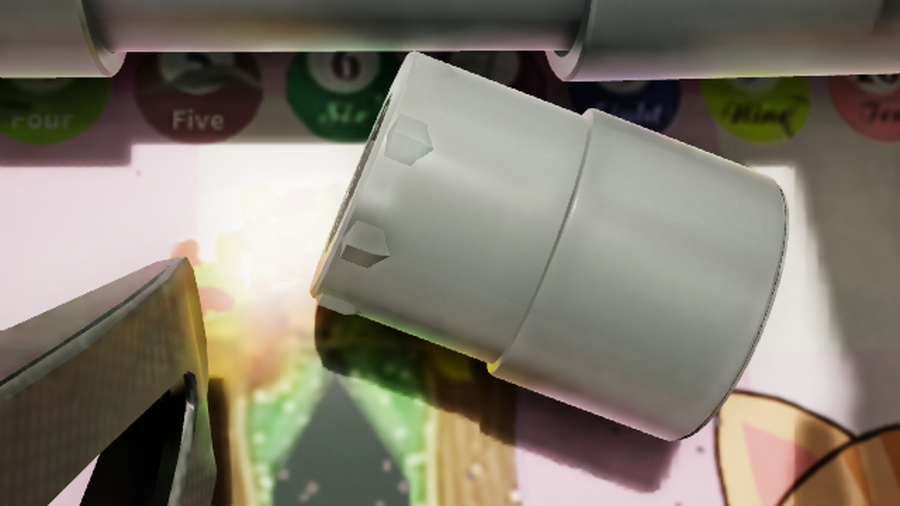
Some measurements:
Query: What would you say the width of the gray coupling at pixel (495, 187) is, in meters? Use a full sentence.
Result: The estimated width of the gray coupling at pixel (495, 187) is 0.031 meters.
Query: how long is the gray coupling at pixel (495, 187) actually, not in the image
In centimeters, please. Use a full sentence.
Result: The true length of the gray coupling at pixel (495, 187), not its pixel size, is 4.4 centimeters.
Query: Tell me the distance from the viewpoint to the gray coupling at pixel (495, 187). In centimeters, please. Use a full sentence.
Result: The estimated depth of the gray coupling at pixel (495, 187) from the camera is 9.7 centimeters.
